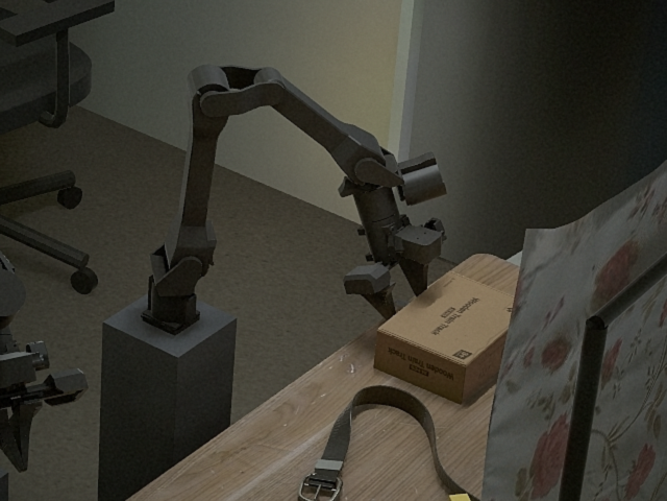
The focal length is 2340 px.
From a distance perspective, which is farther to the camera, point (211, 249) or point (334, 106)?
point (334, 106)

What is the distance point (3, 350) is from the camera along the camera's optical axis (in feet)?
8.82

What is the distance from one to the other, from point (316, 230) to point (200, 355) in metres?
2.00

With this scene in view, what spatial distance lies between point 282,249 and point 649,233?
319.4cm

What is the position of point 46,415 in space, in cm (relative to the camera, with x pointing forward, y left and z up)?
(468.1, 57.4, -33.0)

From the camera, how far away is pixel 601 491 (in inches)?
89.21

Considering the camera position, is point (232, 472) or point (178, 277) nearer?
point (232, 472)

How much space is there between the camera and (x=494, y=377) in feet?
11.04

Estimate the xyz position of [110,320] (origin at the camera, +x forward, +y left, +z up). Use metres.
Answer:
(3.419, 0.325, -0.103)

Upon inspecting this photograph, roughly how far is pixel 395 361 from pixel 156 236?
80.36 inches

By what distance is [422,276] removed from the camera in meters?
3.45

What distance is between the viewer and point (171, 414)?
11.178 feet

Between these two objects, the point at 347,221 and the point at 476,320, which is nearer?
the point at 476,320

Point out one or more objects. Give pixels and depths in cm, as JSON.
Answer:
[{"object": "brown cardboard box", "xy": [439, 341], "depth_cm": 331.0}, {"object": "dark belt", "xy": [324, 480], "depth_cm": 310.0}]

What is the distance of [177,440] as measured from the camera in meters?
3.44

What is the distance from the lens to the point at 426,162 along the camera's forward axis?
3.36m

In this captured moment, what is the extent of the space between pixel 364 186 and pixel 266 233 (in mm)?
2008

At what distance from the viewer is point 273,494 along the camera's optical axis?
3.09 meters
